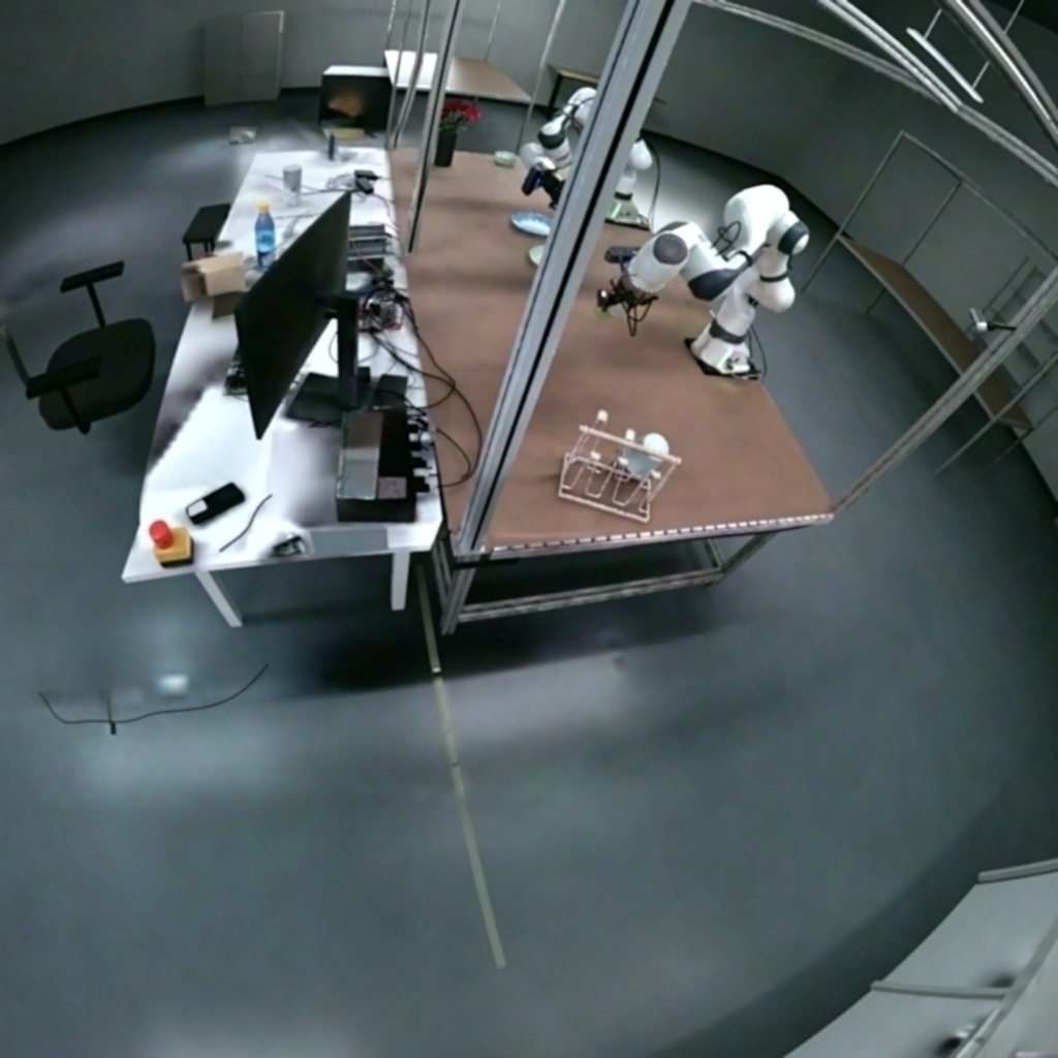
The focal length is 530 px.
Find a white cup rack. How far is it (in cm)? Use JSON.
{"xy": [583, 430], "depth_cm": 110.6}
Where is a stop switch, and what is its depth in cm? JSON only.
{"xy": [173, 542], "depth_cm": 85.8}
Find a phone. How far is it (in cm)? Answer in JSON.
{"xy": [222, 501], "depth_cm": 98.6}
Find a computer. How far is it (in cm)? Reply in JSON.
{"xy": [369, 457], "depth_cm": 104.7}
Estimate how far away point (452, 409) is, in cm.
128.0
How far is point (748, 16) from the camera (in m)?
1.228
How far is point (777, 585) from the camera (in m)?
2.205
